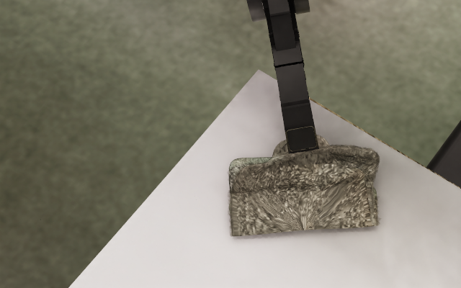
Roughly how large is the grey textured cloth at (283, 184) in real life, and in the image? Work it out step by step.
Physical size ≈ 13.1 cm
Edge pixels: (229, 189), (375, 178)
Apparent size = √((375 - 229)² + (189 - 178)²) = 146 px
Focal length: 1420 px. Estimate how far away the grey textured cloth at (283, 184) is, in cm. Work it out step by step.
Depth = focal length · physical size / apparent size = 1420 · 13.1 / 146 = 127.4 cm
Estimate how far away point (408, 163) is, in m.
1.301
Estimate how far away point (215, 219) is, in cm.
127.4
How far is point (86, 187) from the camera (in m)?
2.019
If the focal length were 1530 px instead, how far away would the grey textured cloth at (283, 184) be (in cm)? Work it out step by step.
Depth = focal length · physical size / apparent size = 1530 · 13.1 / 146 = 137.3 cm
